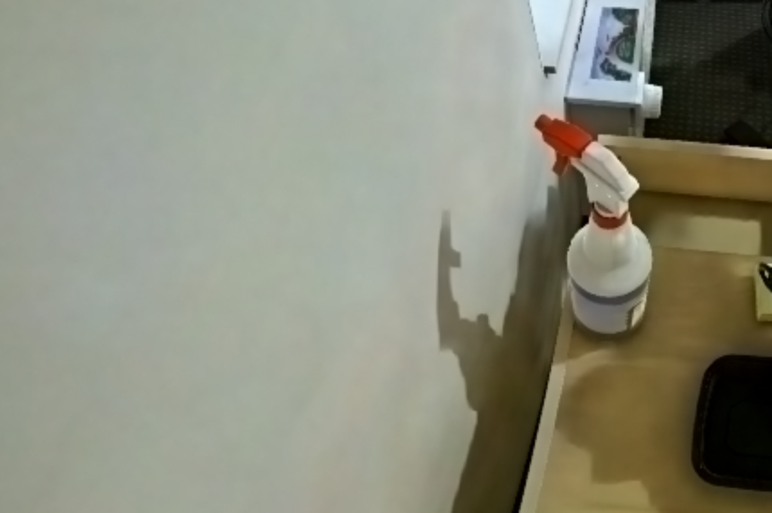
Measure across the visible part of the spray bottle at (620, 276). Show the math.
Actual size ≈ 8.0 cm
Opposite edges: (569, 276), (649, 276)
Apparent size = 649 - 569 = 80 px
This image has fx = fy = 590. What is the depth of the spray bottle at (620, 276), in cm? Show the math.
Distance from the camera = focal length · actual size / apparent size = 590 · 8.0 / 80 = 59.0 cm
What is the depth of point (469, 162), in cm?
60.7
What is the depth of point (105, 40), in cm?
19.8
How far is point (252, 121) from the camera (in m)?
0.290
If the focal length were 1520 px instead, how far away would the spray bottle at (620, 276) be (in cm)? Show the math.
Distance from the camera = focal length · actual size / apparent size = 1520 · 8.0 / 80 = 152.0 cm
